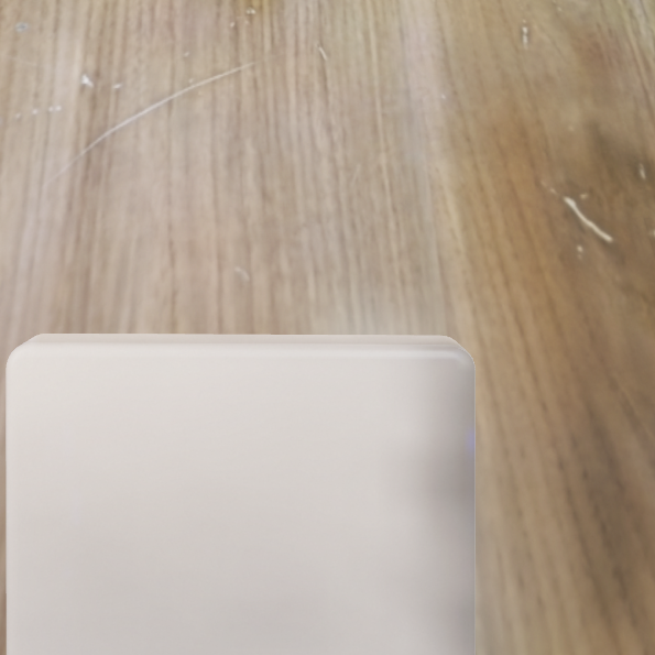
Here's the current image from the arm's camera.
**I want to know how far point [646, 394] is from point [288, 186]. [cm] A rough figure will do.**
13 centimeters

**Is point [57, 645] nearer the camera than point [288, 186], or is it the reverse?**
Point [57, 645]

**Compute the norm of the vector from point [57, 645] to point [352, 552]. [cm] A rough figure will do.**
4 centimeters

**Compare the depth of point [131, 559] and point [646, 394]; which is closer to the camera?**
Point [131, 559]

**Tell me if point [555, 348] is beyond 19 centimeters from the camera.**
Yes

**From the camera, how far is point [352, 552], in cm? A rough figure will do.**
9 centimeters

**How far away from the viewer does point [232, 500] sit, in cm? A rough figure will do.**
9 centimeters

